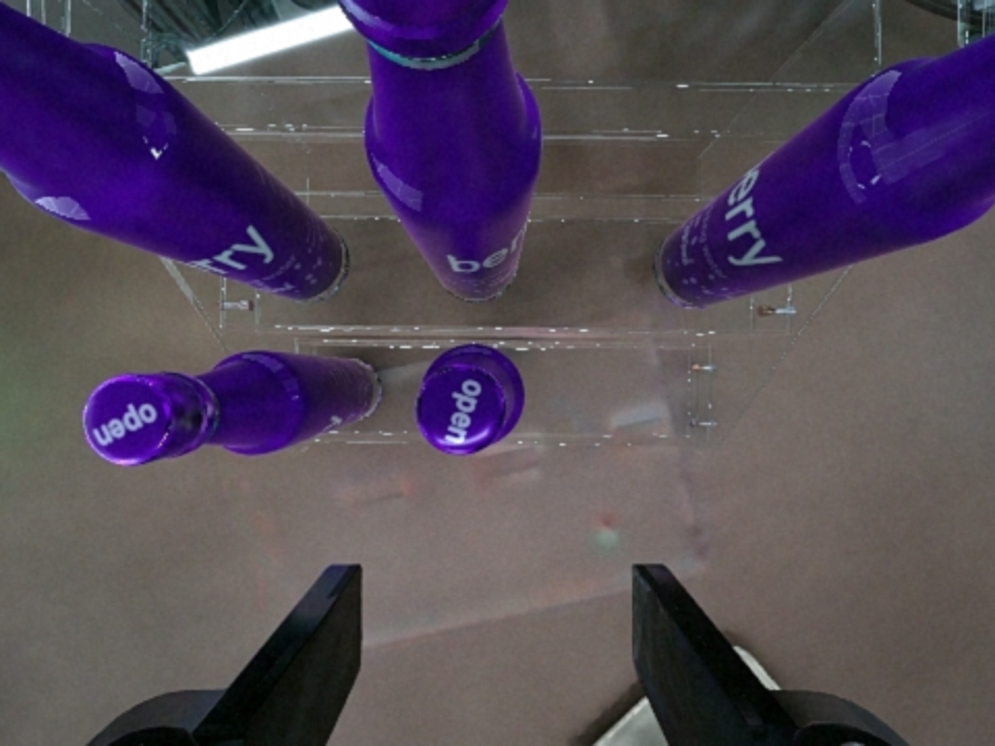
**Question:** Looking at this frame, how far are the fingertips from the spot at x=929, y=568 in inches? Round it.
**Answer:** 17 inches

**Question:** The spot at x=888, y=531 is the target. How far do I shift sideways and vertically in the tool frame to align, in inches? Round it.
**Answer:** 12 inches to the right, 3 inches down

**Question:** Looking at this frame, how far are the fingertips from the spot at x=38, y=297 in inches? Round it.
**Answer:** 17 inches

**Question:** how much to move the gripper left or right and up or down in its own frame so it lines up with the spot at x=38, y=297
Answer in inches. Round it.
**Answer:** 14 inches to the left, 4 inches up

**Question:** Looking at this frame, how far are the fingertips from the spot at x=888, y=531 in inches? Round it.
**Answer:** 15 inches

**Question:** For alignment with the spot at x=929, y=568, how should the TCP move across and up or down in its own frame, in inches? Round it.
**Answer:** 14 inches to the right, 4 inches down

